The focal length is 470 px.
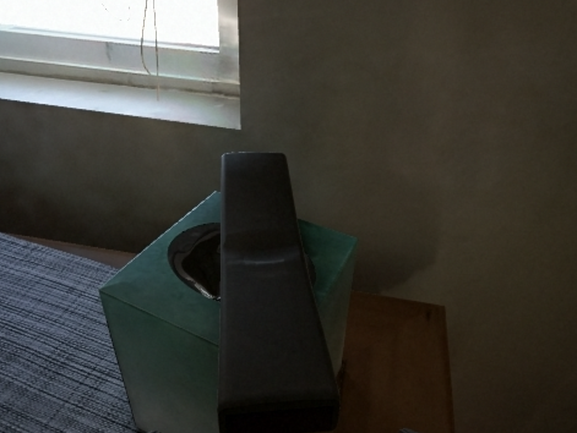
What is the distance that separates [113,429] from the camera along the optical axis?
0.330 metres

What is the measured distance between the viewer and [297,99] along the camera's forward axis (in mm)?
427

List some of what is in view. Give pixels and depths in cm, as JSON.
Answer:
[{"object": "dark grey bar", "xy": [286, 370], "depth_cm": 18.8}]

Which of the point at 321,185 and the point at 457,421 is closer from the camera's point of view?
the point at 321,185

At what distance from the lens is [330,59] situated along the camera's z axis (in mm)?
399

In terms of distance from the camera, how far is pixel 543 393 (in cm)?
58.1

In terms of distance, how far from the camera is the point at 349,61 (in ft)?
1.301

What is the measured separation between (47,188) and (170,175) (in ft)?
0.549

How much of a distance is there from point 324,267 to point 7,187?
0.473m

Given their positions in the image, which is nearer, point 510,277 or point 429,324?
point 429,324

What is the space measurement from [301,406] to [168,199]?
0.388 m

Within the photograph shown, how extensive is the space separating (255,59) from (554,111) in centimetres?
26.0

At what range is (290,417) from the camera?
0.602 feet

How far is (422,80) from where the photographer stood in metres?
0.392

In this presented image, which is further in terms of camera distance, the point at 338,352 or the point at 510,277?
the point at 510,277

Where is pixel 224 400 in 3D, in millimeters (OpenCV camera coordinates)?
(-23, 68, 178)

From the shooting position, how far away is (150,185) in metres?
0.525

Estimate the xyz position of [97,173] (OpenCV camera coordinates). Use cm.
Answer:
(-21.5, -5.0, 53.1)
